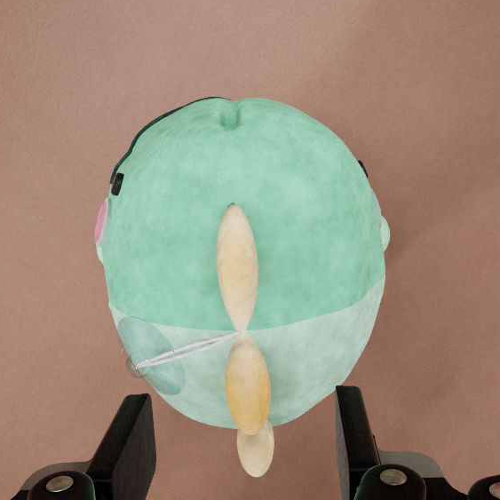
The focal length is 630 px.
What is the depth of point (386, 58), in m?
0.348
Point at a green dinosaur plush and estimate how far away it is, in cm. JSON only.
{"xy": [218, 236], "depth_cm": 18.5}
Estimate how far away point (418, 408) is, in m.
0.397
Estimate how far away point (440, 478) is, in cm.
12.3
